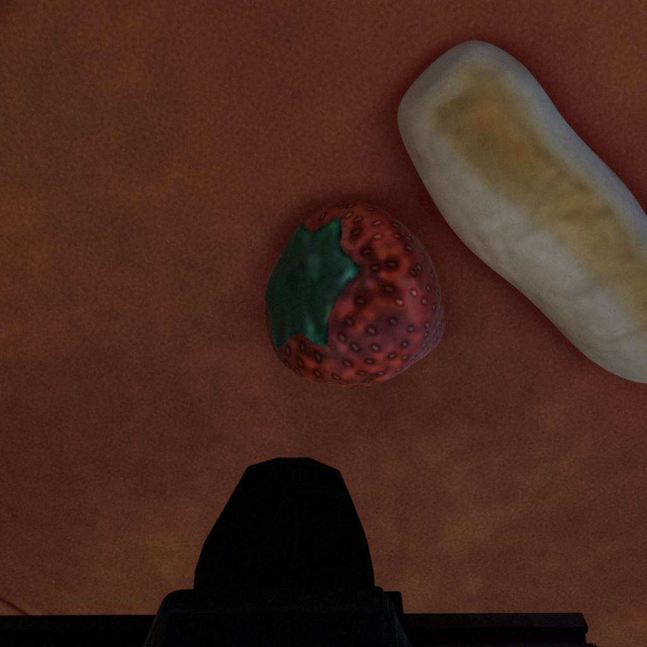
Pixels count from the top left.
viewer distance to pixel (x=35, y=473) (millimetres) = 206
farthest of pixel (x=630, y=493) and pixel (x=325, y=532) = pixel (x=630, y=493)
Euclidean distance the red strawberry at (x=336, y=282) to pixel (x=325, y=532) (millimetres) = 50
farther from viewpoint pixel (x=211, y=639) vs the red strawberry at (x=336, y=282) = red strawberry at (x=336, y=282)
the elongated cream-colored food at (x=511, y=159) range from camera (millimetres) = 150
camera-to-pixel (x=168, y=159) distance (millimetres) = 170
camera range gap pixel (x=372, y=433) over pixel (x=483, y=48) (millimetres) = 55
